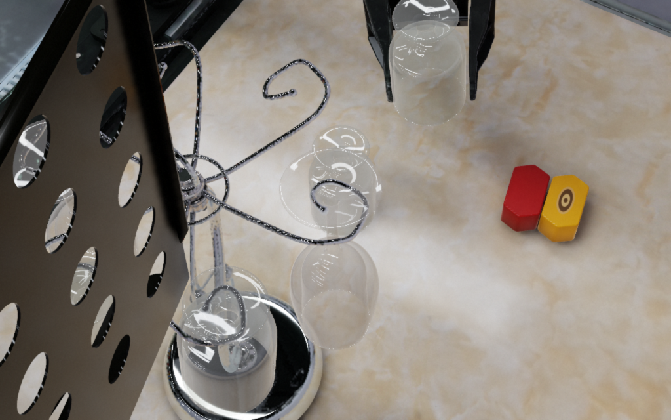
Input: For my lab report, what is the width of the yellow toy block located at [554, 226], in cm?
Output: 3.8
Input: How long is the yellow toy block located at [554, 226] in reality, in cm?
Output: 7.2
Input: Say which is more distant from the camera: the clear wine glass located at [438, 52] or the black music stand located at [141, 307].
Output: clear wine glass
